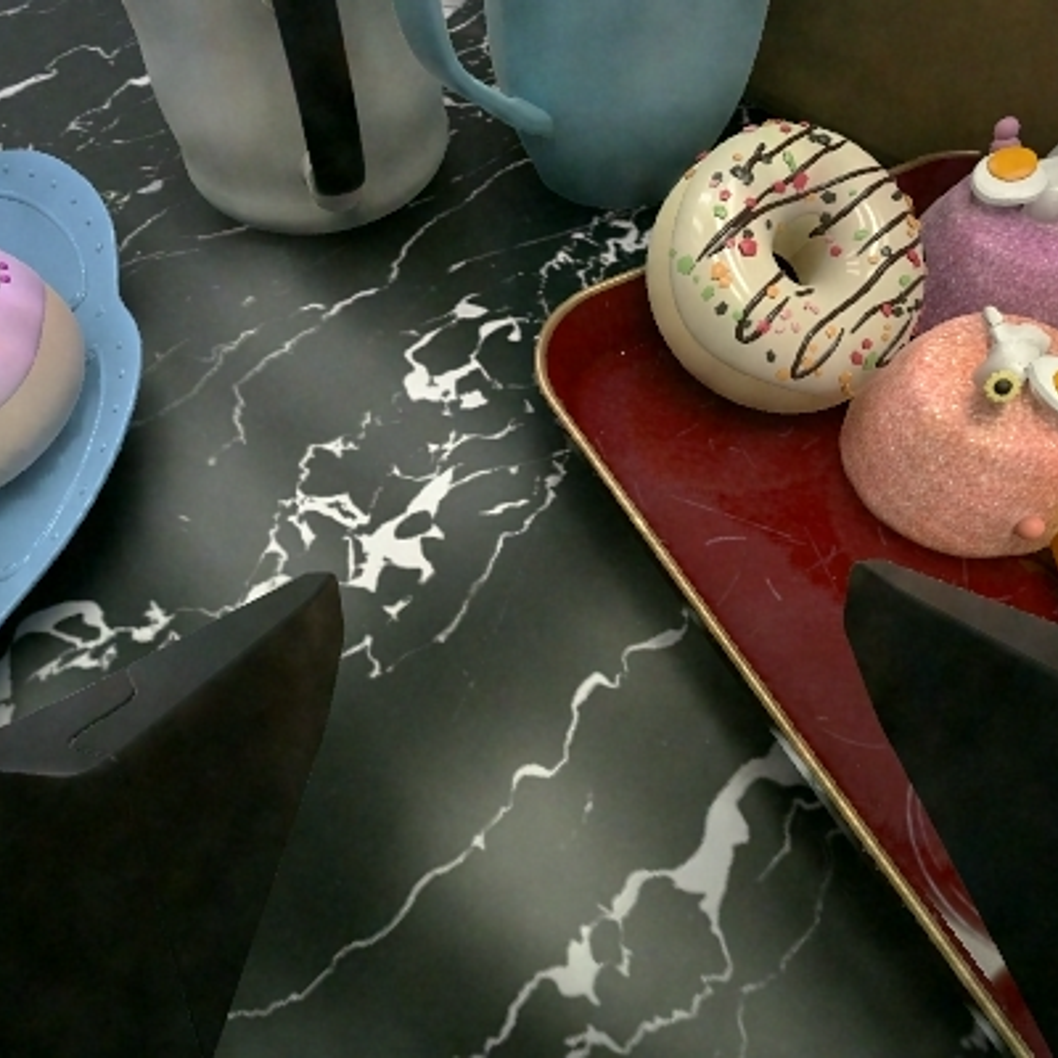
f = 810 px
How far is the purple donut at x=1, y=376 from where the picture was taken? Report lengths in cm. Answer in JSON.
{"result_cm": 17.6}
What's the minimum gripper opening that fits around the white donut at x=781, y=321? Report lengths in cm. Answer in JSON.
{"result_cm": 6.5}
So how far away from us is the white donut at x=781, y=321 in this picture? Report lengths in cm. Answer in JSON.
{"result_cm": 17.9}
